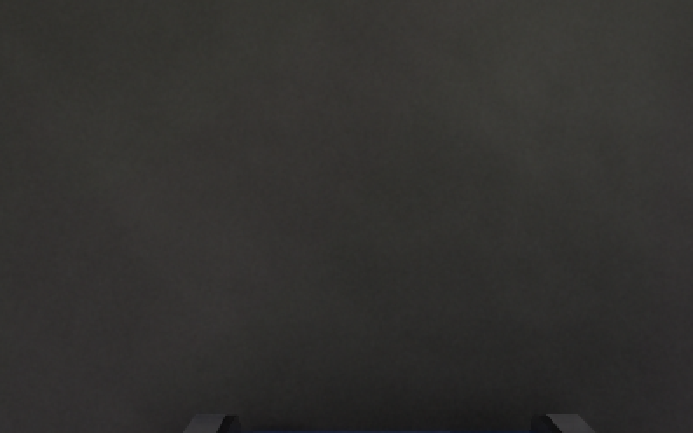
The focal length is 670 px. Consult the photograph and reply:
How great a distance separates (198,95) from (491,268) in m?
0.06

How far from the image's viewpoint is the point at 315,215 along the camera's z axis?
0.12m

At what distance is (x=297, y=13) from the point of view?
0.12m

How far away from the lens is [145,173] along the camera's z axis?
12.3 cm

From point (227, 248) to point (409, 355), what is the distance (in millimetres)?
39

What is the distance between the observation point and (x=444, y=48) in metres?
0.12

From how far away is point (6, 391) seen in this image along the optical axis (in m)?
0.13

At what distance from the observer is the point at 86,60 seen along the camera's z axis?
0.402ft

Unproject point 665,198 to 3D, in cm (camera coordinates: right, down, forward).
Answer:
(5.8, -0.3, 12.3)

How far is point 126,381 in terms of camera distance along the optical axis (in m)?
0.12

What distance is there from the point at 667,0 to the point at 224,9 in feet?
0.26

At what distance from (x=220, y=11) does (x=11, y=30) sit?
0.04 meters

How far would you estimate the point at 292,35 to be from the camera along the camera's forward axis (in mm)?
122

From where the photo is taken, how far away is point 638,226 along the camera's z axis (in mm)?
123

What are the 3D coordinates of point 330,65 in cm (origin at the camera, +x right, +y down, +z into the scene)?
(-0.3, -2.7, 12.2)

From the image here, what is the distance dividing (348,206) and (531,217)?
34 mm

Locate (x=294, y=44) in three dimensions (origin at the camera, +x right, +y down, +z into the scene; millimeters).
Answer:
(-9, -31, 122)

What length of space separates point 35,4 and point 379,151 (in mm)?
67
